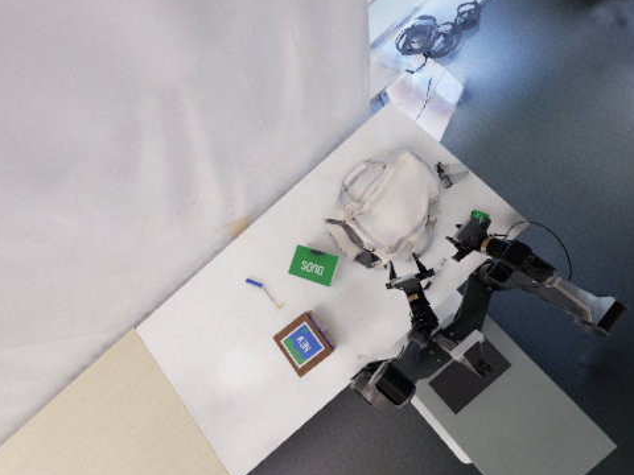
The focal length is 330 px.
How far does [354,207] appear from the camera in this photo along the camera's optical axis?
1268 mm

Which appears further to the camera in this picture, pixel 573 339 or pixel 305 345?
pixel 573 339

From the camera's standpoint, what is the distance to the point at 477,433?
1.167 meters

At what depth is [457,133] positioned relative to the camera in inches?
82.86

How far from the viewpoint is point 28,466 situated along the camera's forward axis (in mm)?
1379

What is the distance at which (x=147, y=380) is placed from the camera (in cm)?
136.5

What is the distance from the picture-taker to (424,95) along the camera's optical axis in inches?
85.07

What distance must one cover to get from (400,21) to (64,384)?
2.825 meters

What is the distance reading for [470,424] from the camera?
3.854 ft

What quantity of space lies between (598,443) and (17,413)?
225.0 centimetres

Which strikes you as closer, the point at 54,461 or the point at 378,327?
the point at 378,327

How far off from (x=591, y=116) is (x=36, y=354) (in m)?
3.000

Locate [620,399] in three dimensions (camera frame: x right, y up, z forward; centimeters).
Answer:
(157.5, -84.2, 173.8)

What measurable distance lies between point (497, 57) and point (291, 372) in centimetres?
229.9

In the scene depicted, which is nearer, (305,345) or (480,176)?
(305,345)

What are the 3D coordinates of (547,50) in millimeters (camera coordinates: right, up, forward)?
(1465, 1189, 2108)

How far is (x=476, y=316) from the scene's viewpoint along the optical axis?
1201 mm
